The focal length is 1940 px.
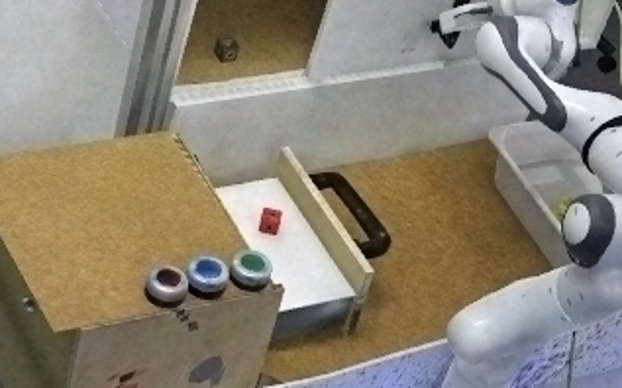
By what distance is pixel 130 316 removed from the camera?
3185 millimetres

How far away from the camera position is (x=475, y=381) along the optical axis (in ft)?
11.533

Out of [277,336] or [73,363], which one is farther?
[277,336]

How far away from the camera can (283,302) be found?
135.41 inches

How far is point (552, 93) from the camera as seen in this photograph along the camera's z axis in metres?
3.285

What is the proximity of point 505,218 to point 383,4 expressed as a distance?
539 mm

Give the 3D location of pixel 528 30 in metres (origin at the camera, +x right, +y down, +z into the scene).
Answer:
(0.373, -0.282, 3.381)

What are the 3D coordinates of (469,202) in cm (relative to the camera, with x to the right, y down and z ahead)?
(31.6, 1.7, 391.9)

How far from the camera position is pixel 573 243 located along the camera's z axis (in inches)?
125.77

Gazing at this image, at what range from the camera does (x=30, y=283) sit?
3.190m

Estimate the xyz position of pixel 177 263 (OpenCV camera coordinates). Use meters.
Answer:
(-0.227, 0.119, 3.303)

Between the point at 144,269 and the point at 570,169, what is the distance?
45.14 inches

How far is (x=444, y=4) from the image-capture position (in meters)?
3.731

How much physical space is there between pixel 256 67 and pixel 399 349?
0.597 meters

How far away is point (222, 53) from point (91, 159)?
36.6 cm

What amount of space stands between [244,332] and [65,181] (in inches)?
16.18

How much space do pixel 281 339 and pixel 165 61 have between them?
546mm

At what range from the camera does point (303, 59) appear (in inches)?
147.20

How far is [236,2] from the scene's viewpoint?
3.824 metres

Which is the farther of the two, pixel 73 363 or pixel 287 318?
pixel 287 318
